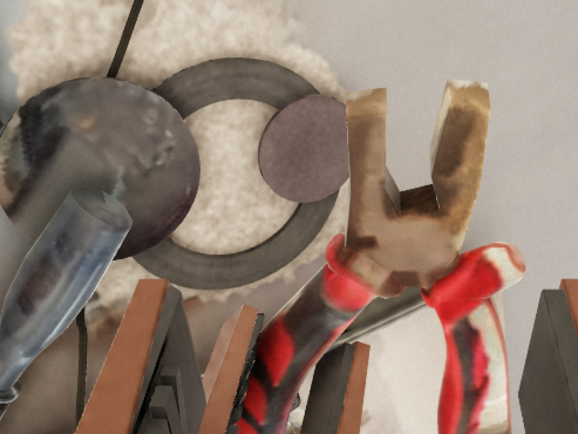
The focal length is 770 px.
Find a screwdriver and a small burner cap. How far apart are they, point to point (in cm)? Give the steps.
Screwdriver: pixel (75, 256), depth ~ 32.9 cm
Small burner cap: pixel (308, 161), depth ~ 39.7 cm
Gap across the image ~ 10.8 cm
Depth gap = 39.7 - 32.9 = 6.8 cm
Straight-line distance = sqrt(gap across the image**2 + depth gap**2) = sqrt(10.8**2 + 6.8**2) = 12.8 cm
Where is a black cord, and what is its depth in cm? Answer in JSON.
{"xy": [79, 324], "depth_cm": 36.8}
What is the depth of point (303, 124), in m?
0.386
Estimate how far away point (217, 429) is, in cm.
19.8
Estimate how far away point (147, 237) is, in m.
0.372
